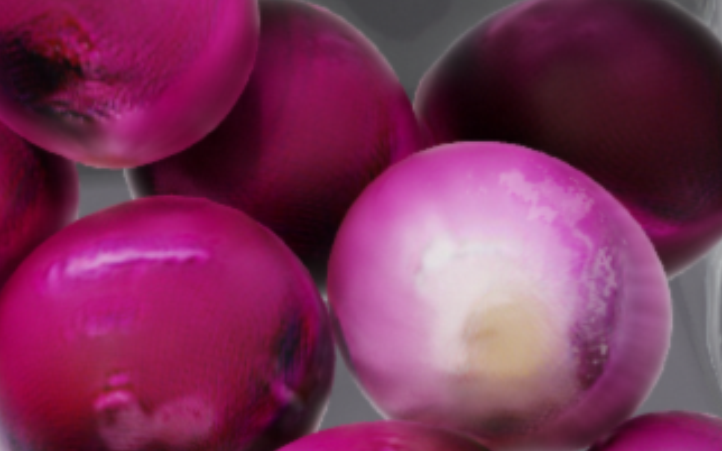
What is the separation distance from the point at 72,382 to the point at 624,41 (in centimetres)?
16.3

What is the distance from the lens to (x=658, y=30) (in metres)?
0.667

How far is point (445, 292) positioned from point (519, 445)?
41 millimetres

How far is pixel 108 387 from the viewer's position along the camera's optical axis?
608 mm

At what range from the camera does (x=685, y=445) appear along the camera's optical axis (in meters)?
0.613

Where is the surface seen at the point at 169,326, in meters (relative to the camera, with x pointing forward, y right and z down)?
(0.610, -0.043, 0.023)

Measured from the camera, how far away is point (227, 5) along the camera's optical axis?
0.621 meters

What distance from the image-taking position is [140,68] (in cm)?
61.1

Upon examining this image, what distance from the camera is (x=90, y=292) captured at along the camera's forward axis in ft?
2.035

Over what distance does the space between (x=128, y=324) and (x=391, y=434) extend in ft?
0.214

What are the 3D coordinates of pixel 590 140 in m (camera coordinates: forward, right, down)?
(0.658, 0.057, -0.021)

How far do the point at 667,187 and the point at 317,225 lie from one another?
0.285 feet

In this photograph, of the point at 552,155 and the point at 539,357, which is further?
the point at 552,155

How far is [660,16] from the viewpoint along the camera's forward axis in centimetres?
67.1

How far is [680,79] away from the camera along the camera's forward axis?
661 millimetres

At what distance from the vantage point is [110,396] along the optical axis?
60.8 cm

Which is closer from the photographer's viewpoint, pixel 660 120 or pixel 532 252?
pixel 532 252

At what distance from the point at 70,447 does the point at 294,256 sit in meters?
0.071

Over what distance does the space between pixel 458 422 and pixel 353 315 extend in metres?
0.037

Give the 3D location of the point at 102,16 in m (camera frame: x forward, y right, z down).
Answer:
(0.609, -0.058, -0.047)
